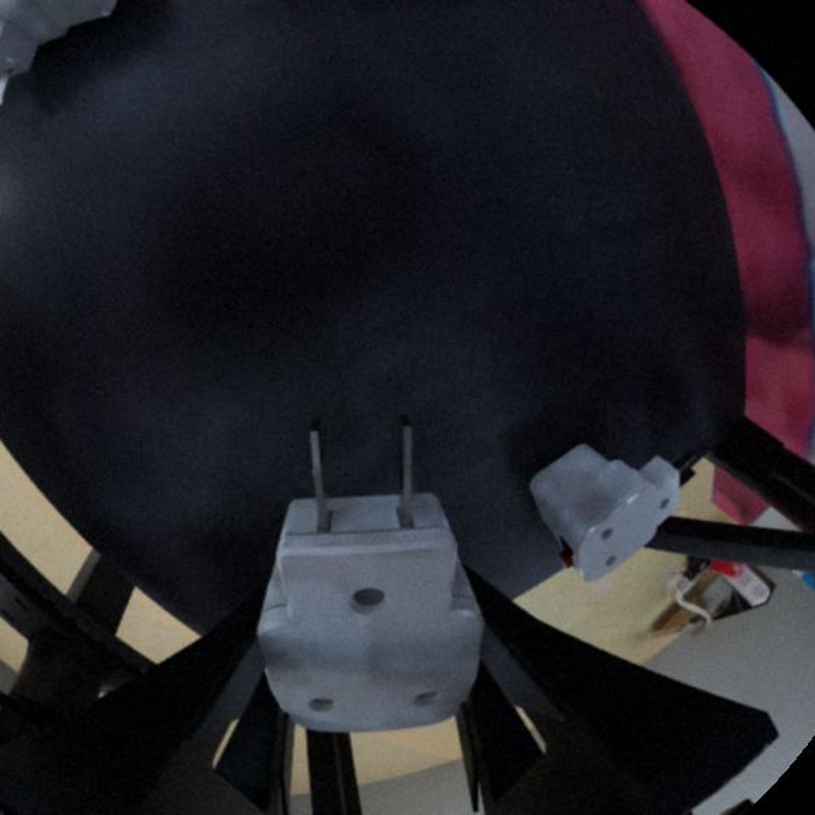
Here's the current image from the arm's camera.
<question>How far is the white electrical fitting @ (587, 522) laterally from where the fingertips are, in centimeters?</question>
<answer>8.9cm to the right</answer>
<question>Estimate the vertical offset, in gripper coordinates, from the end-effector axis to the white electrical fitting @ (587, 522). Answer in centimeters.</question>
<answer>1.2cm down</answer>
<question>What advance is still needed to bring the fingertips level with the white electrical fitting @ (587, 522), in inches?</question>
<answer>1.3in</answer>
